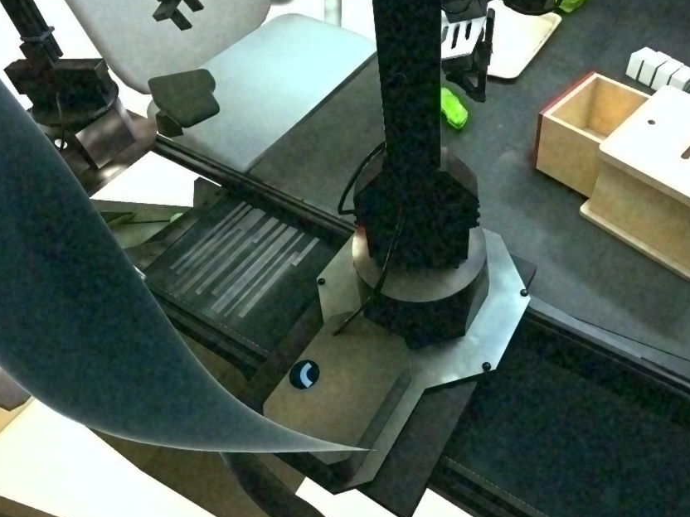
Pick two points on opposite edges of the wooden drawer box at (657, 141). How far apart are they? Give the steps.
Real size ~ 18.6 cm
Opposite edges: (604, 230), (687, 93)
Size in the image = sqrt((687 - 604)**2 + (230 - 93)**2) = 160 px
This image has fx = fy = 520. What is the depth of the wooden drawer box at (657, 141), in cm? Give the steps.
Distance = focal length * real size / size in the image = 520 * 18.6 / 160 = 60.5 cm
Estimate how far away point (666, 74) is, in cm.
76.6
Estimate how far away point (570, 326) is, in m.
0.545
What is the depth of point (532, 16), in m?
0.942
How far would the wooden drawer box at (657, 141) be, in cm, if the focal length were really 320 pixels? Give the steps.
Distance = focal length * real size / size in the image = 320 * 18.6 / 160 = 37.2 cm
